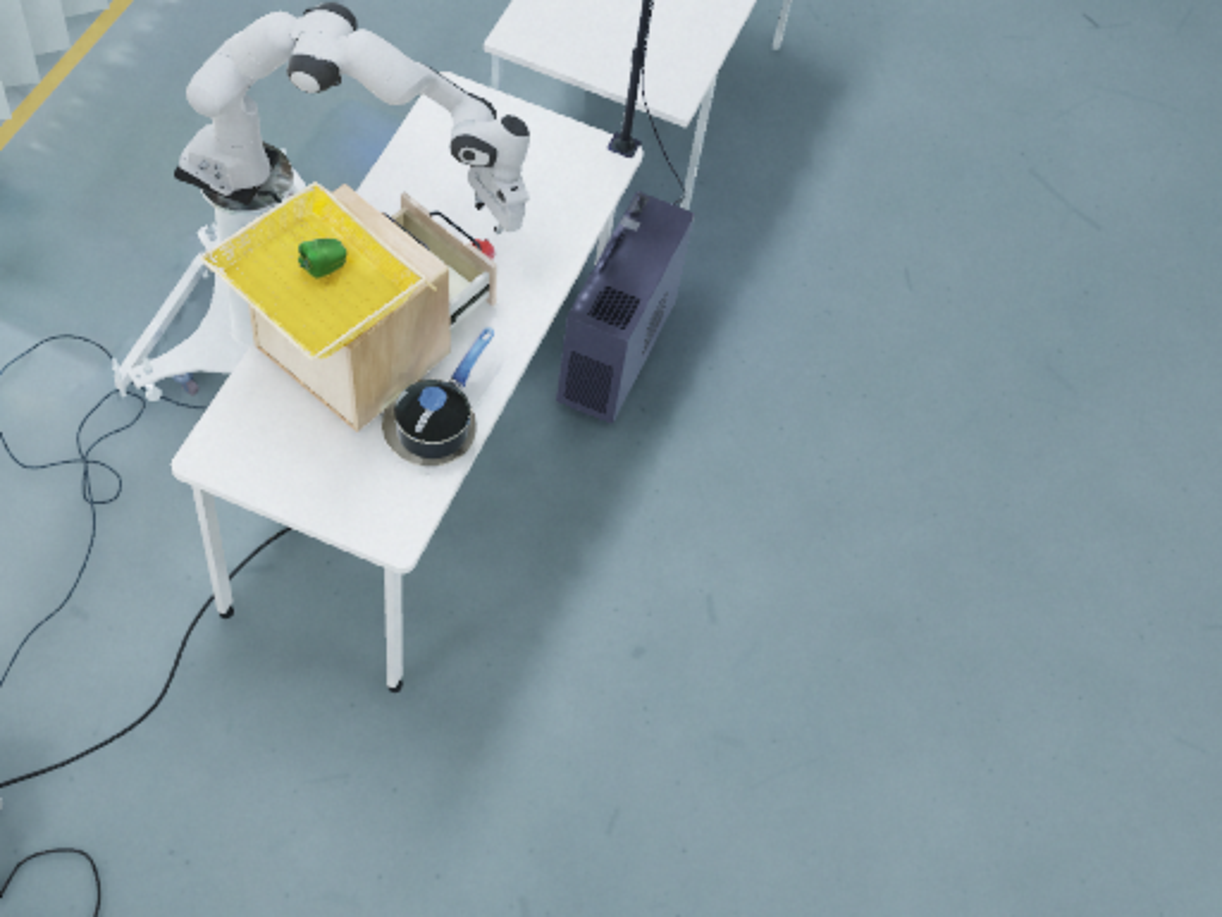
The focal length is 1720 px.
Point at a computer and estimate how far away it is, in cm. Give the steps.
Location: (607, 368)
Endpoints: (570, 407), (674, 205)
Size in pixels = √((674 − 570)² + (407 − 205)²) = 227 px
Real size ≈ 64.1 cm
Depth = focal length × real size ÷ size in pixels = 1720 × 64.1 ÷ 227 = 485.7 cm
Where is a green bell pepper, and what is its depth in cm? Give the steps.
Location: (316, 266)
Endpoints: (298, 259), (346, 259)
Size in pixels = 346 − 298 = 48 px
Real size ≈ 10.1 cm
Depth = focal length × real size ÷ size in pixels = 1720 × 10.1 ÷ 48 = 361.9 cm
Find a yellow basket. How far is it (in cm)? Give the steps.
Location: (323, 220)
Endpoints: (257, 218), (374, 324)
Size in pixels = √((374 − 257)² + (324 − 218)²) = 158 px
Real size ≈ 35.4 cm
Depth = focal length × real size ÷ size in pixels = 1720 × 35.4 ÷ 158 = 385.4 cm
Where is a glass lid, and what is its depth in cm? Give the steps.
Location: (435, 421)
Endpoints: (394, 411), (470, 411)
Size in pixels = 470 − 394 = 76 px
Real size ≈ 17.0 cm
Depth = focal length × real size ÷ size in pixels = 1720 × 17.0 ÷ 76 = 384.7 cm
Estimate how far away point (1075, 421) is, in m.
5.103
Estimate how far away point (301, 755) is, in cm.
430.6
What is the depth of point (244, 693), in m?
4.379
